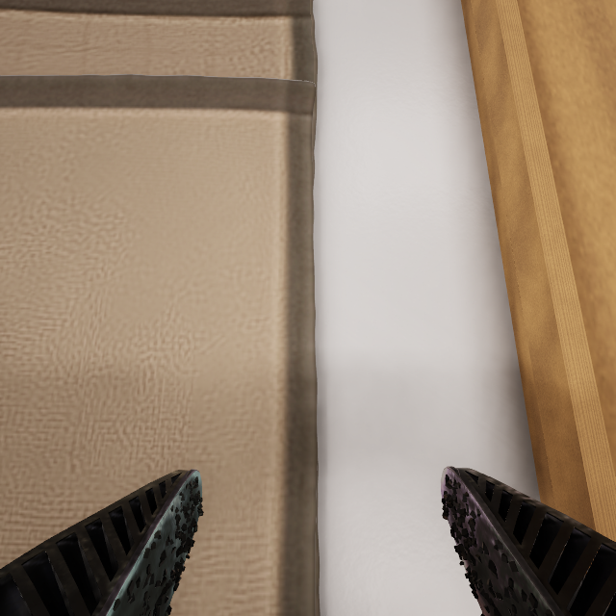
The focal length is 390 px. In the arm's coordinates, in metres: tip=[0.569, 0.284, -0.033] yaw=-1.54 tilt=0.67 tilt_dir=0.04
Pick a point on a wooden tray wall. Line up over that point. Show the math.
Wooden tray wall: at (544, 316)
Spot straight below the gripper: (317, 446)
Offset right in the image ≈ 0.071 m
Offset up in the image ≈ 0.040 m
Image right, in the arm's axes = (cos(yaw), sin(yaw)) = (cos(-1.54), sin(-1.54)) = (0.031, -1.000)
Image up, in the arm's axes = (-sin(yaw), cos(yaw)) = (1.000, 0.031)
Move = offset right * image right + offset up * image up = 0.071 * (0.031, -1.000) + 0.040 * (1.000, 0.031) = (0.042, -0.070) m
New position = tip + move = (0.569, 0.284) + (0.042, -0.070) = (0.611, 0.214) m
Length of the move = sqrt(0.042^2 + (-0.070)^2) = 0.082 m
Lined up before moving (within 0.02 m)? 0.082 >= 0.02, so no
